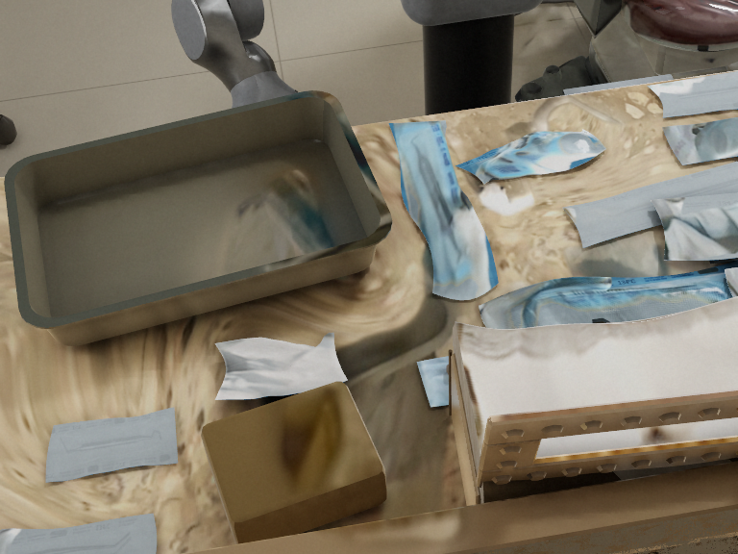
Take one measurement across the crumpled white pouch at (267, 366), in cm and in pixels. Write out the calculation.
True size ≈ 9.2 cm
Endpoints: (225, 370), (339, 362)
Size in the image = √((339 − 225)² + (370 − 362)²) = 114 px
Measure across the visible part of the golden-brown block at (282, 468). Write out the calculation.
True size ≈ 11.7 cm
Endpoints: (217, 490), (371, 439)
Size in the image = √((371 − 217)² + (490 − 439)²) = 162 px
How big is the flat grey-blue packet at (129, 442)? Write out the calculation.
True size ≈ 10.1 cm
Endpoints: (47, 455), (175, 435)
Size in the image = √((175 − 47)² + (455 − 435)²) = 130 px
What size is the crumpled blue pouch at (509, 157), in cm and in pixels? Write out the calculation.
True size ≈ 14.5 cm
Endpoints: (455, 166), (602, 143)
Size in the image = √((602 − 455)² + (166 − 143)²) = 149 px
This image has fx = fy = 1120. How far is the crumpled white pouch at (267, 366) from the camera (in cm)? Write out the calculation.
Depth = focal length × true size ÷ size in the image = 1120 × 9.2 ÷ 114 = 90.4 cm
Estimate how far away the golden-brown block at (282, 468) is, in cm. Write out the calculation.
Depth = focal length × true size ÷ size in the image = 1120 × 11.7 ÷ 162 = 80.9 cm
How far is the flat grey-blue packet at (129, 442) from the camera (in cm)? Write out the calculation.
Depth = focal length × true size ÷ size in the image = 1120 × 10.1 ÷ 130 = 87.0 cm
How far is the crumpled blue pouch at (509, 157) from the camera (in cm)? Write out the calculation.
Depth = focal length × true size ÷ size in the image = 1120 × 14.5 ÷ 149 = 109.0 cm
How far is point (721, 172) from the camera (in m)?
1.045
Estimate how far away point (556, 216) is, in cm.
102.3
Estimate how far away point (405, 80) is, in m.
2.712
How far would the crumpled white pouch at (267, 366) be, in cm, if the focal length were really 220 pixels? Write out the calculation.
Depth = focal length × true size ÷ size in the image = 220 × 9.2 ÷ 114 = 17.8 cm
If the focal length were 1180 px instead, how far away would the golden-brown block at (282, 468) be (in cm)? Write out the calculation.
Depth = focal length × true size ÷ size in the image = 1180 × 11.7 ÷ 162 = 85.2 cm
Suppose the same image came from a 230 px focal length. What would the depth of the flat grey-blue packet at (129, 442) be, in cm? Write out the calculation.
Depth = focal length × true size ÷ size in the image = 230 × 10.1 ÷ 130 = 17.9 cm
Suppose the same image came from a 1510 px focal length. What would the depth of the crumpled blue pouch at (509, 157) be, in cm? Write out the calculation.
Depth = focal length × true size ÷ size in the image = 1510 × 14.5 ÷ 149 = 146.9 cm
